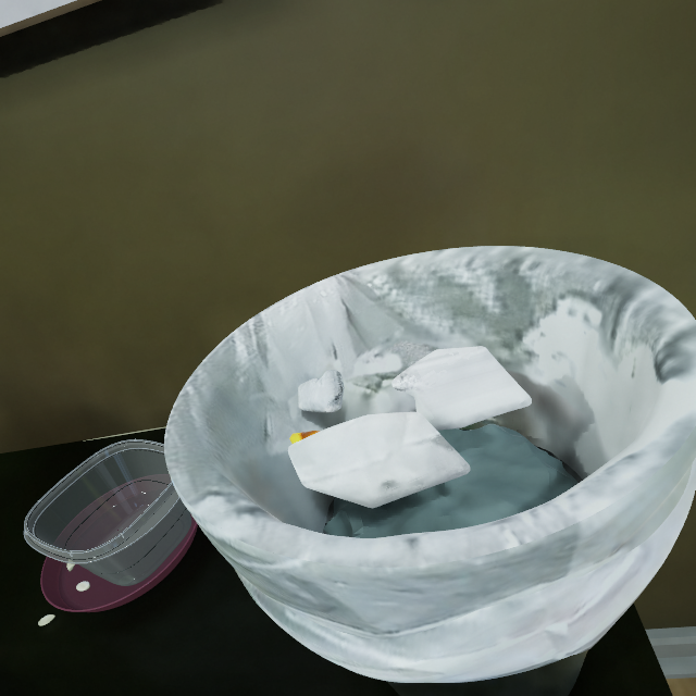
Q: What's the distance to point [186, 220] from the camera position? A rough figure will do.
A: 62 cm, roughly.
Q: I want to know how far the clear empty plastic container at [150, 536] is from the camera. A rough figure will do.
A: 53 cm, roughly.
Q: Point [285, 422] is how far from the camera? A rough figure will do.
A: 38 cm, roughly.
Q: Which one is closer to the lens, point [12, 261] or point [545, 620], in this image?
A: I'd say point [545, 620].
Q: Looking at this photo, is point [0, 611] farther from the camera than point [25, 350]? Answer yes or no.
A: No
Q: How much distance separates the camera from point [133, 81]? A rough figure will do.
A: Looks like 54 cm.
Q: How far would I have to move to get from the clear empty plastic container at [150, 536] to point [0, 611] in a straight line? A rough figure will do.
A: Close to 21 cm.
